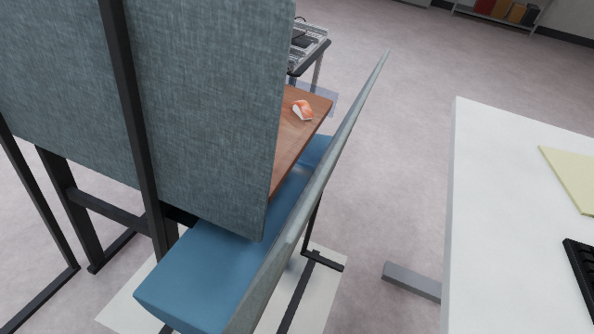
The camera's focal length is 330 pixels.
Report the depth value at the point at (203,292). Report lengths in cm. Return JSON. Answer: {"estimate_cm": 64.1}
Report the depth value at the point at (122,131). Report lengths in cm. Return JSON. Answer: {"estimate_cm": 59.9}
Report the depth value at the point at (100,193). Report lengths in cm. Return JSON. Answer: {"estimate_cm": 138.5}
